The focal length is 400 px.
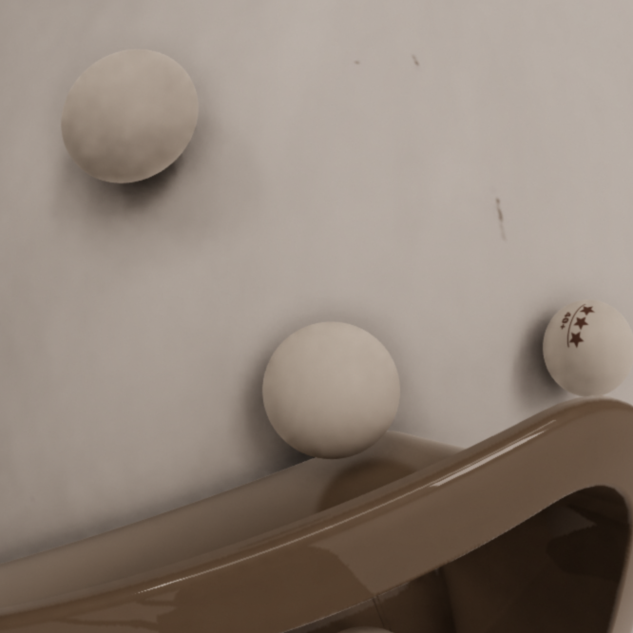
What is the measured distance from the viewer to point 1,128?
108 millimetres

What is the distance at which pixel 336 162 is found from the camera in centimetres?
13.5

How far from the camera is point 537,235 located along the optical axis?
0.503 ft

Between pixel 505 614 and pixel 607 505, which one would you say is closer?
pixel 607 505

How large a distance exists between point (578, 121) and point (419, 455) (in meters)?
0.181

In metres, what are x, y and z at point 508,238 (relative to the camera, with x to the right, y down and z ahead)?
(0.077, -0.034, 0.150)

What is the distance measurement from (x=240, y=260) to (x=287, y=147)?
42mm

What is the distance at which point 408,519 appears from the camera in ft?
0.148

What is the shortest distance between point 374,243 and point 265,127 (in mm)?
56

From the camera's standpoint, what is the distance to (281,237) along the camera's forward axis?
5.22 inches

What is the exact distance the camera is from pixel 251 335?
132mm

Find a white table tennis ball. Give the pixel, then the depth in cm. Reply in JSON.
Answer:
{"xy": [134, 105], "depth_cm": 8.4}

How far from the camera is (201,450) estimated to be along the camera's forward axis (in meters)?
0.131

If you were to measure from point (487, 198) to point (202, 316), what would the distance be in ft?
0.380

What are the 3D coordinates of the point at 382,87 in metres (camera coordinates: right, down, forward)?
(0.023, -0.088, 0.136)

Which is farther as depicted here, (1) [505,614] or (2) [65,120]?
(1) [505,614]

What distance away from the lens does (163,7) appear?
0.117m

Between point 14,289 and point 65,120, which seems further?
point 14,289
